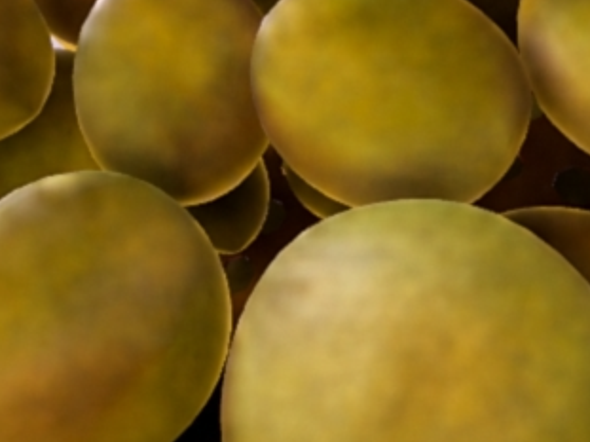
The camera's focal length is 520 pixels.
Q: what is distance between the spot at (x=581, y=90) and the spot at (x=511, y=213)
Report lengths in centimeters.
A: 4.2 cm
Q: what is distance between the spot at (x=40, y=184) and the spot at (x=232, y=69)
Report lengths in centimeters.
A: 4.1 cm
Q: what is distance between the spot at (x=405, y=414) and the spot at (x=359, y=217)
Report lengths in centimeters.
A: 2.5 cm
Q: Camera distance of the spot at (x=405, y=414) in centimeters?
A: 5.2 cm
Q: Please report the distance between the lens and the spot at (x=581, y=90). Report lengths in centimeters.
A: 7.1 cm
